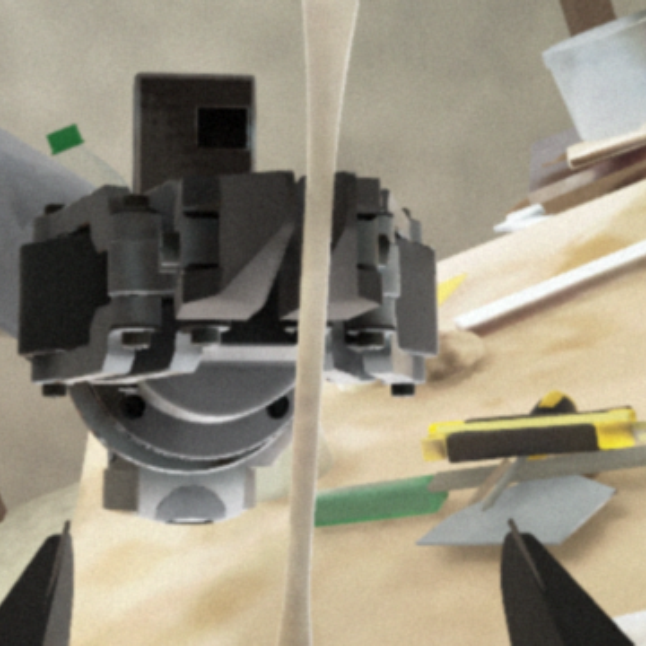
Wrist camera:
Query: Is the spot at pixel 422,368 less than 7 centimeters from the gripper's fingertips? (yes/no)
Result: no
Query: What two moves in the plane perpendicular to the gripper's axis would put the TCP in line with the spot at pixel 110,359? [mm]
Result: left by 25 millimeters, then down by 50 millimeters
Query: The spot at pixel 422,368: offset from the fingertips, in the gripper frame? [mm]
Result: right by 40 millimeters, then down by 72 millimeters, then forward by 143 millimeters
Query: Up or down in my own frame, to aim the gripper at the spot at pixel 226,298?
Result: down
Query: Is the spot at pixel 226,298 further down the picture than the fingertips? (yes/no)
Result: no
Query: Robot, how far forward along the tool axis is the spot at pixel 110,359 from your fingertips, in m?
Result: approx. 0.112 meters
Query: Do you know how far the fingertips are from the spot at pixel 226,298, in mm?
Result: approx. 81 millimeters
